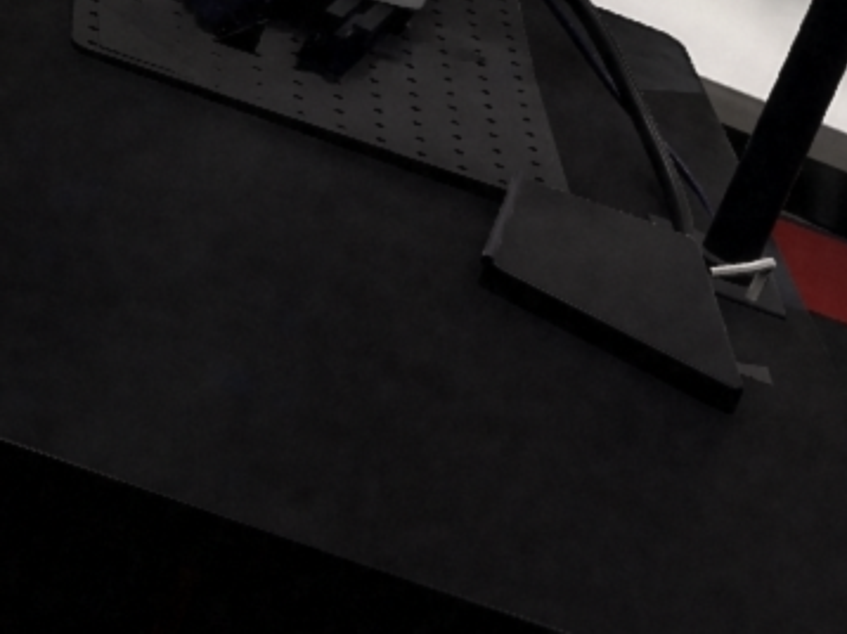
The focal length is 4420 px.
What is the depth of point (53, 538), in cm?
295.6
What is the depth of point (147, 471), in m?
1.993
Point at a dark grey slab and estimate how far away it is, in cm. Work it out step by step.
Location: (616, 306)
Edges: (497, 219), (726, 334)
Apparent size = sqrt((726 - 497)**2 + (334 - 219)**2) = 256 px
Physical size ~ 14.3 cm
Depth = focal length * physical size / apparent size = 4420 * 14.3 / 256 = 246.9 cm
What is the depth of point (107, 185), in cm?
231.0
